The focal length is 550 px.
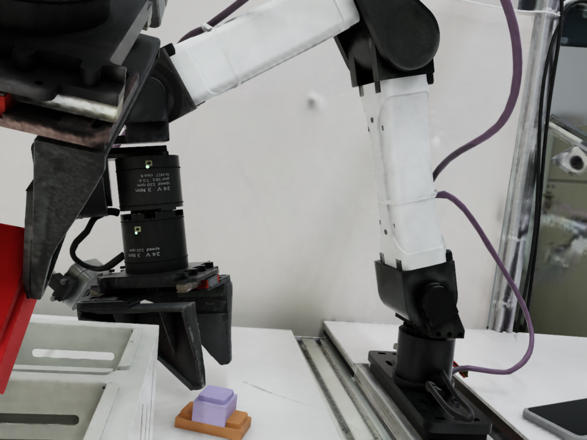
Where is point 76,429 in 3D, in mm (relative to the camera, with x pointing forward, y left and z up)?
(270, 106, -103)

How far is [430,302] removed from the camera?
55.7cm

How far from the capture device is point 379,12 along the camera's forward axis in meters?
0.505

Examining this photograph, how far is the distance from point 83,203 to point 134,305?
0.959 ft

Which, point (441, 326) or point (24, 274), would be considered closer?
point (24, 274)

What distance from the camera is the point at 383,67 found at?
527 millimetres

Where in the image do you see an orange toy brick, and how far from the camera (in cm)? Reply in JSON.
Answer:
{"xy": [241, 419], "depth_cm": 50.2}

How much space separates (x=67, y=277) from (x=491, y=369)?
484 millimetres

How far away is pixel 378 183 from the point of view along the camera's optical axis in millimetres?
580

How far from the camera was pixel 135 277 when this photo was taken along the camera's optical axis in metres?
0.476

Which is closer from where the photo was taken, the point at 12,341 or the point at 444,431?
the point at 12,341

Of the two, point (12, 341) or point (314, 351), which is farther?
point (314, 351)

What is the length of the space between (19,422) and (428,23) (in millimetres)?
463

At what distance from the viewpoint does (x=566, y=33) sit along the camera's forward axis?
954mm

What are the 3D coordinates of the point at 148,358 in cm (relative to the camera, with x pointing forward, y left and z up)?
(30.9, 8.1, -7.8)

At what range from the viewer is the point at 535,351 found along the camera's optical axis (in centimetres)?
86.5

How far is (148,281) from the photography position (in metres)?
0.474

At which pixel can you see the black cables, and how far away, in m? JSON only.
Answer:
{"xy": [555, 34], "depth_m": 0.911}
